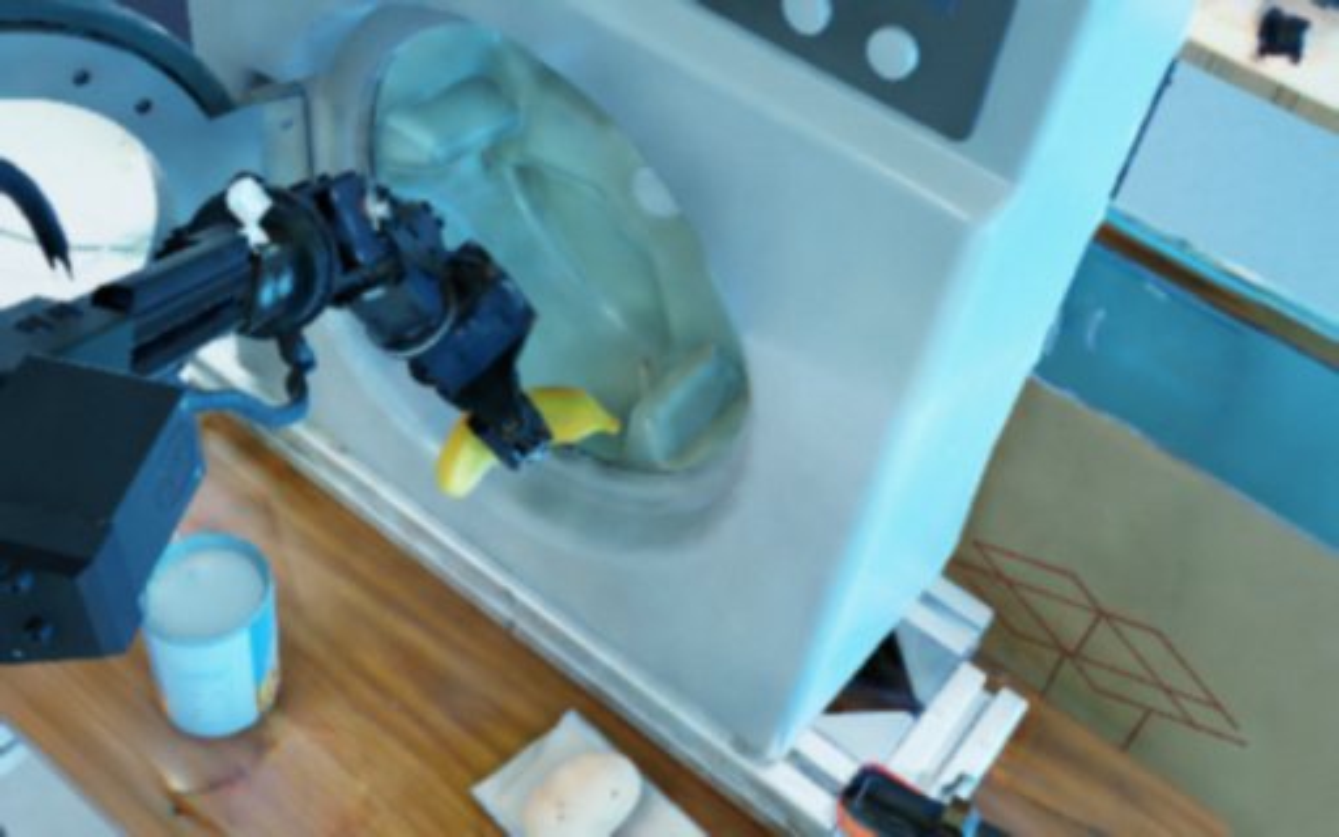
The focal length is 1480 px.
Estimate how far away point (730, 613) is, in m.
0.657
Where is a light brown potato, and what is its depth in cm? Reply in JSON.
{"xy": [597, 806], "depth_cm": 69.0}
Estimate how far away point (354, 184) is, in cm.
52.9
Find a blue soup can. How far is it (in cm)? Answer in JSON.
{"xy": [207, 626], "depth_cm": 68.0}
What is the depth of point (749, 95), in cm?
48.3
